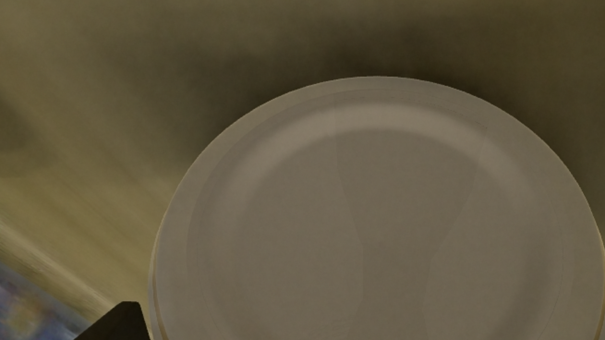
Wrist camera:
Input: Would you say the cream milk tea bottle at pixel (296, 331) sits under 0.1 m away from the camera?
Output: yes
Input: How far is pixel (289, 106) from where the picture was taken?
Output: Approximately 0.100 m.
Input: Give me the depth of pixel (566, 121).
Output: 0.102 m from the camera.
